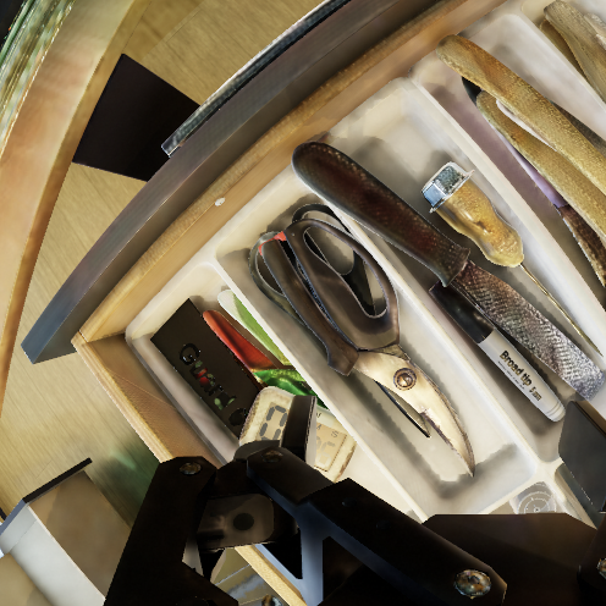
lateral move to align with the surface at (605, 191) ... 13 centimetres to the right
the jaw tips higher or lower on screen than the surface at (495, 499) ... higher
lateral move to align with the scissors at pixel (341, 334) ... 4 centimetres to the left
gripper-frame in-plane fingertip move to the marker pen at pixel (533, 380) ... 10 centimetres to the right, 5 centimetres down
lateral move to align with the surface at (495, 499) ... 8 centimetres to the right
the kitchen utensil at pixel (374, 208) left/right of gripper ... left
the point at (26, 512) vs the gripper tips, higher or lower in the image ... lower
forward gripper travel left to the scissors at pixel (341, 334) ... 18 centimetres
